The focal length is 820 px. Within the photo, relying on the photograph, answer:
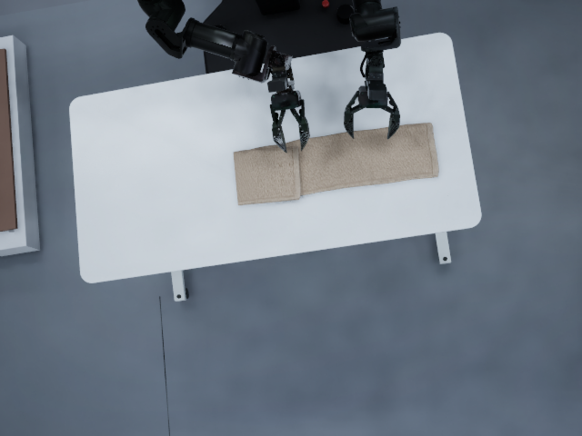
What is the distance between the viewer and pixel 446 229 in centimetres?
231.1

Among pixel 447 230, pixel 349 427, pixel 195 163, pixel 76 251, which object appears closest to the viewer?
pixel 447 230

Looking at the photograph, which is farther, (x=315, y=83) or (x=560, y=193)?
(x=560, y=193)

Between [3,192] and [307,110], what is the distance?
4.803 feet

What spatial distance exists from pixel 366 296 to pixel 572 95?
42.97 inches

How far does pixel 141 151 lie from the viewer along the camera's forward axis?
2503 millimetres

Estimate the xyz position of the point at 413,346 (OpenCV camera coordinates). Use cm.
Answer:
(45.3, 47.6, 303.4)

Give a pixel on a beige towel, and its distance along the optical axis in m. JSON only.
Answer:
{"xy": [254, 173], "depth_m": 2.422}

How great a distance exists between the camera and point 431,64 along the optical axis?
7.893ft

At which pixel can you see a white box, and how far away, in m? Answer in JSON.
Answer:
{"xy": [27, 224], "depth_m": 3.262}

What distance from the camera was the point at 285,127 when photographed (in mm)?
2443

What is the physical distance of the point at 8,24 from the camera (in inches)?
139.82

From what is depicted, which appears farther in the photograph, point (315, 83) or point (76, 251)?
point (76, 251)

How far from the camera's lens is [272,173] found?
94.95 inches

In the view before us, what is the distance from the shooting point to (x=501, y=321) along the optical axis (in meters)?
3.000

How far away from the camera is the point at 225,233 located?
2.413 meters

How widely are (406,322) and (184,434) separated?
945mm

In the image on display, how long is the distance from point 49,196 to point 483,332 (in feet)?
5.947

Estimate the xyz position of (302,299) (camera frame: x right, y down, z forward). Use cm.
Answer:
(4.3, 31.1, 313.2)
